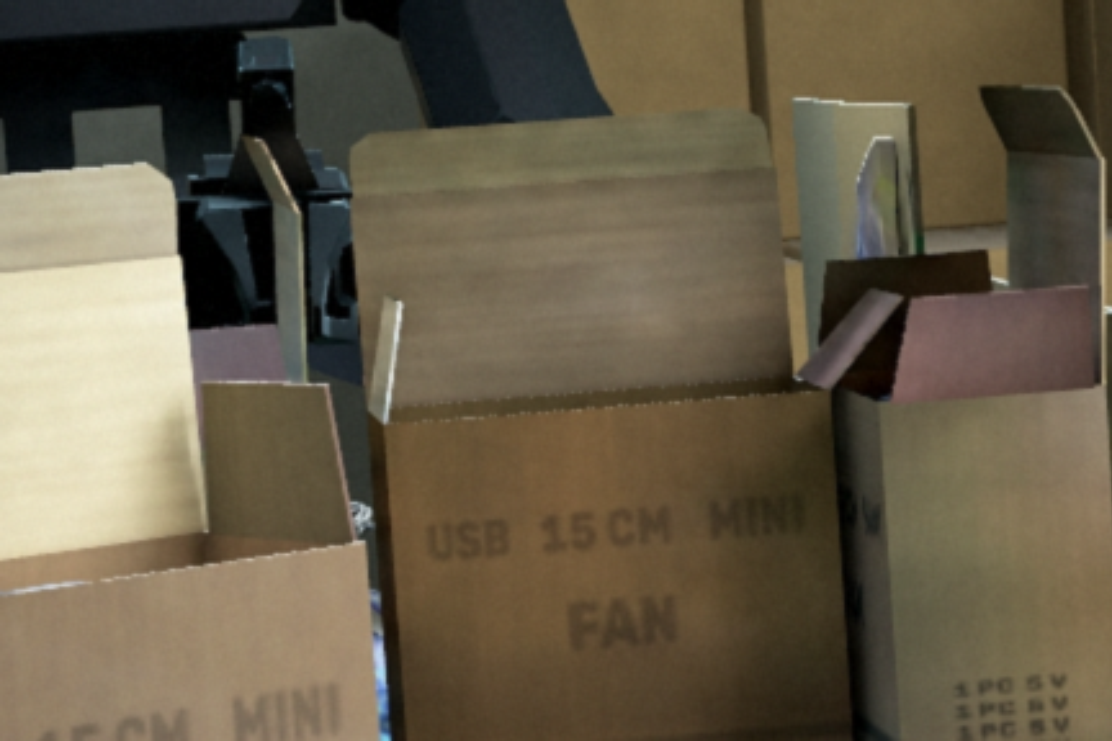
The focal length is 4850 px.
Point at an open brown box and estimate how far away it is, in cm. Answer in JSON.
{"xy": [549, 536], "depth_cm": 207.6}
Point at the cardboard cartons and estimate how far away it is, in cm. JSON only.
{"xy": [889, 191], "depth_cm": 232.6}
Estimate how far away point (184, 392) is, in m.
1.652
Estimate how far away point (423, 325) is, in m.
2.161
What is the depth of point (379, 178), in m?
2.167
